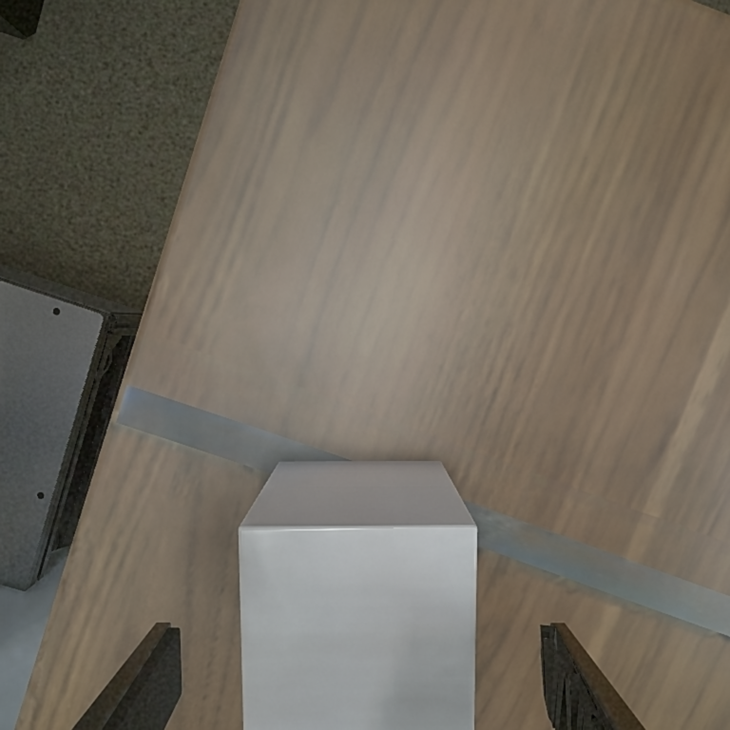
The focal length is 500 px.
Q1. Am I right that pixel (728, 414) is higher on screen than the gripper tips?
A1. Yes.

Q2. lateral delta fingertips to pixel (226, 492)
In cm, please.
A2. 5.5 centimeters to the left to line up with pixel (226, 492).

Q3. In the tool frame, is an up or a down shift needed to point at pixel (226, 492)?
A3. For pointing at pixel (226, 492), the required vertical shift in the gripper's own frame is up.

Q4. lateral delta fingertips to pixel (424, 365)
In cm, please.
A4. 2.5 centimeters to the right to line up with pixel (424, 365).

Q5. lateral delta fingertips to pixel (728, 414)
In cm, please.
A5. 14.7 centimeters to the right to line up with pixel (728, 414).

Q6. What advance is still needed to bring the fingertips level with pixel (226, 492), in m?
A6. Around 0.070 meters to go.

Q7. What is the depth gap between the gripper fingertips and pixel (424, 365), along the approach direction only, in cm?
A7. Roughly 7.0 centimeters ahead of the tips.

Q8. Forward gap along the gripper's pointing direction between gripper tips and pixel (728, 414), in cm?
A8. Pixel (728, 414) is 7.0 centimeters ahead.

